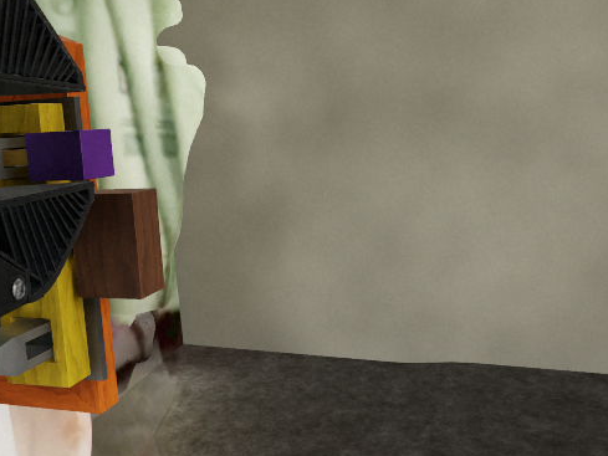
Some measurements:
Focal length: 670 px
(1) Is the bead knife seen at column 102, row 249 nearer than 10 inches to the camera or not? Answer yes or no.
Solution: yes
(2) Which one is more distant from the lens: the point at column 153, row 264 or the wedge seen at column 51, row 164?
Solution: Looks like the point at column 153, row 264.
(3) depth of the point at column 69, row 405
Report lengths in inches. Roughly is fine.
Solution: Around 9 inches.
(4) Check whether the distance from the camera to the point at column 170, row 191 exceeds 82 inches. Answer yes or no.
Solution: no
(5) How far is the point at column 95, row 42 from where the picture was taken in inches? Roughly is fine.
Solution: Its depth is about 41 inches.
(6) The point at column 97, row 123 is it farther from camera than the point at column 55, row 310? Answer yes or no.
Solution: yes
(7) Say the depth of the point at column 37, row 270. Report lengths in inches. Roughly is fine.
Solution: About 6 inches from the camera.
